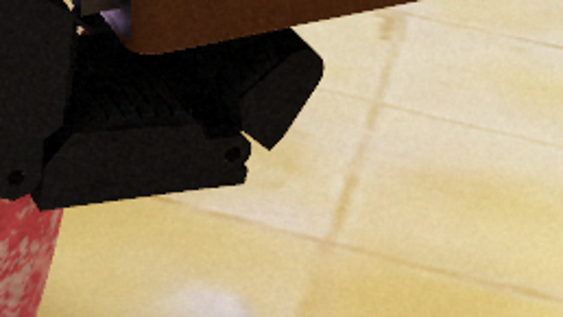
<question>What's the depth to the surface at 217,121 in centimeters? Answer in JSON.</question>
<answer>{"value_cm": 29.4}</answer>
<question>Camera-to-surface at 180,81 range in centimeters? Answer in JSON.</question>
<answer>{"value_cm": 31.8}</answer>
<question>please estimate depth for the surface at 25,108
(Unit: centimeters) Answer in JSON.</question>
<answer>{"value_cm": 25.6}</answer>
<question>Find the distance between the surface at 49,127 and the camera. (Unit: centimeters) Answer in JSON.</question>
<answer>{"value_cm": 26.2}</answer>
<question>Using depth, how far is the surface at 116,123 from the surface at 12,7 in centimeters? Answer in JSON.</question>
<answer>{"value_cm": 4.0}</answer>
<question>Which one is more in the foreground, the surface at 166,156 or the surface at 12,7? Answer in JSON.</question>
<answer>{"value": "surface at 12,7"}</answer>
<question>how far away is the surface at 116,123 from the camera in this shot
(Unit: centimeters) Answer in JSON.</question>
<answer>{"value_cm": 27.2}</answer>
